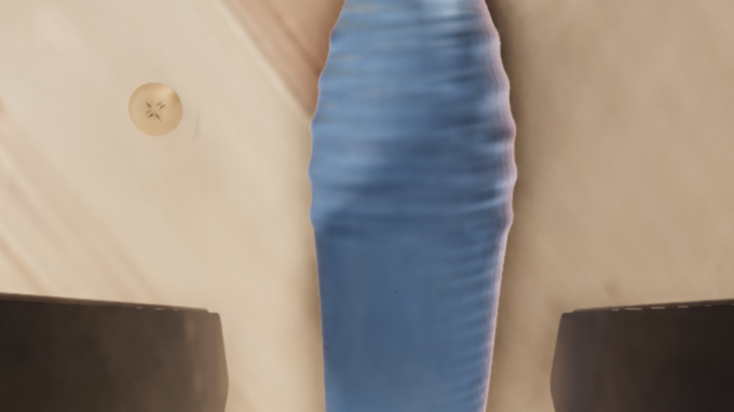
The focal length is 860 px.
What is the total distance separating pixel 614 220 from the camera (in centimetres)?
11.5

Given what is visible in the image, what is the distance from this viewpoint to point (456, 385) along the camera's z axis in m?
0.103

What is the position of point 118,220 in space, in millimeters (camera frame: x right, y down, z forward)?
(-34, 2, 116)

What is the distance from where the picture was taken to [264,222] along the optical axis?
0.116 meters

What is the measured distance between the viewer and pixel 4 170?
0.375ft

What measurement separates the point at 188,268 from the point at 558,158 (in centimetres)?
5.2

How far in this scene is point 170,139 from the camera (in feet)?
0.371

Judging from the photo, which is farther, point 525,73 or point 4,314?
point 525,73

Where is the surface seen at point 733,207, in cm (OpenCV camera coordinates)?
(4.9, 0.0, 11.5)

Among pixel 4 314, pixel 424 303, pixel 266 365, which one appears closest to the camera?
pixel 4 314

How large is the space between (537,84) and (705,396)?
0.061 metres

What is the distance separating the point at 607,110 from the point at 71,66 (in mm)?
70

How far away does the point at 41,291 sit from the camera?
0.388ft

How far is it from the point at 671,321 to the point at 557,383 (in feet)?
0.120

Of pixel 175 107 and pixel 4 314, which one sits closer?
pixel 4 314

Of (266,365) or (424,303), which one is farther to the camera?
(266,365)

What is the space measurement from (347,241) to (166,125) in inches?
1.21

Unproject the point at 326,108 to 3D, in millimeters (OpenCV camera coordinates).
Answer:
(-5, -11, 100)

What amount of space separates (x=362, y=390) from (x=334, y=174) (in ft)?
0.086

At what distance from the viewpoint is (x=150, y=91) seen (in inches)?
4.38

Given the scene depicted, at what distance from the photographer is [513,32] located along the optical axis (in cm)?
10.9

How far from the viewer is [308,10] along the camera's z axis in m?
0.109

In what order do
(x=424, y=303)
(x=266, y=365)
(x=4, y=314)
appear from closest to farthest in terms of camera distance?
(x=4, y=314) → (x=424, y=303) → (x=266, y=365)
